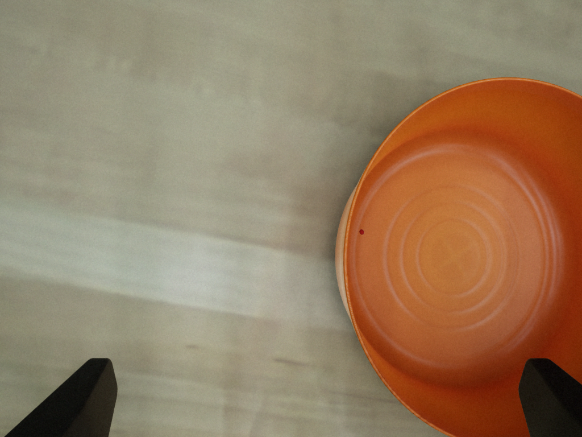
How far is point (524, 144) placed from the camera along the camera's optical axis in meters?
0.210

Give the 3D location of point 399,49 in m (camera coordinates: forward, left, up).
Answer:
(0.218, -0.044, 0.068)

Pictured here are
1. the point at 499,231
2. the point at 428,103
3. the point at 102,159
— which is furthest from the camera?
the point at 499,231

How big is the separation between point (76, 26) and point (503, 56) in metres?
0.170

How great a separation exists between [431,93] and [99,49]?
0.130 m

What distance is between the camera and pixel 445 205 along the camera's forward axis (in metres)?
0.215

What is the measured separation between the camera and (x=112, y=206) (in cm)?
19.3

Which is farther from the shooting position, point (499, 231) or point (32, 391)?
point (499, 231)

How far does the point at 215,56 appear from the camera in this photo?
7.98 inches

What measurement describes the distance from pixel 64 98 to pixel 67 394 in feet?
0.412

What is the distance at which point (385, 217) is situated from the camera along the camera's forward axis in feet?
0.689

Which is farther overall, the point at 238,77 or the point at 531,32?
the point at 531,32

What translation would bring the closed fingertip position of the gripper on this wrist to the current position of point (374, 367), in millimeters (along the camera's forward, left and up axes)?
(46, -19, -11)

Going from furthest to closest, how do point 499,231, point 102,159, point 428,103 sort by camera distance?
point 499,231
point 102,159
point 428,103

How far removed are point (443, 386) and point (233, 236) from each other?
0.098 meters

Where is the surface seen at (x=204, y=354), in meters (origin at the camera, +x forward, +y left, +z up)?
(0.197, 0.032, -0.050)

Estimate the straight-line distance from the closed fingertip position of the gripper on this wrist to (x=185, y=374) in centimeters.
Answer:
9.5

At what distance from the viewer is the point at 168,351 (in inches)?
7.67

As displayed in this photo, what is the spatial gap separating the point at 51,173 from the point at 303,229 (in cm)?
9.3

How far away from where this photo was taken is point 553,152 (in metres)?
0.205

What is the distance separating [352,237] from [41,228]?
11.3cm

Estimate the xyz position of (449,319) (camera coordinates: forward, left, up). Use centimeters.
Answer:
(21.3, -6.3, -4.0)

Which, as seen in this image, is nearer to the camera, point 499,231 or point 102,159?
point 102,159

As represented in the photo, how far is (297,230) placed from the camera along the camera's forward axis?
0.206 metres

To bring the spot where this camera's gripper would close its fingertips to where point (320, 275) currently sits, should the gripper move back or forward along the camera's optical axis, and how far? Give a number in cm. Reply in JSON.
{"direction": "forward", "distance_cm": 9.3}

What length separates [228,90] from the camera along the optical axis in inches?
8.00

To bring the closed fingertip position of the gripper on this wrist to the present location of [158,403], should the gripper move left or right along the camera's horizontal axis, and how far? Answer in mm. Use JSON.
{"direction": "left", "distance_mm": 53}
